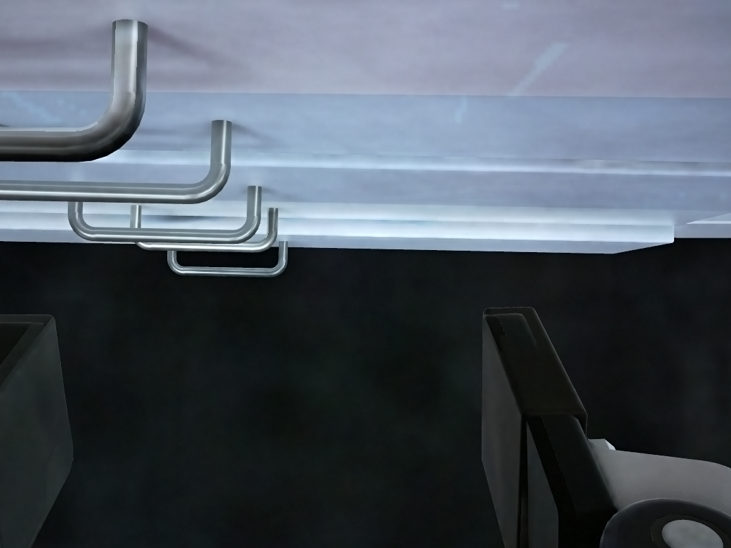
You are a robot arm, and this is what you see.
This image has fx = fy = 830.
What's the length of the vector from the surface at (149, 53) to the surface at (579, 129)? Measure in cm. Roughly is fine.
~18 cm.

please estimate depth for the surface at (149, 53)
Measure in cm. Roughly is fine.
~22 cm.

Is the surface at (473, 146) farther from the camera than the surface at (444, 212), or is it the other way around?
The surface at (444, 212).

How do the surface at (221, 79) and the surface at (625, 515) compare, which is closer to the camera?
The surface at (625, 515).

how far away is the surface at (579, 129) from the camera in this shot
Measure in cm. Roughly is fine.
~33 cm.

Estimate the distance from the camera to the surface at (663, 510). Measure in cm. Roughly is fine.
~6 cm.

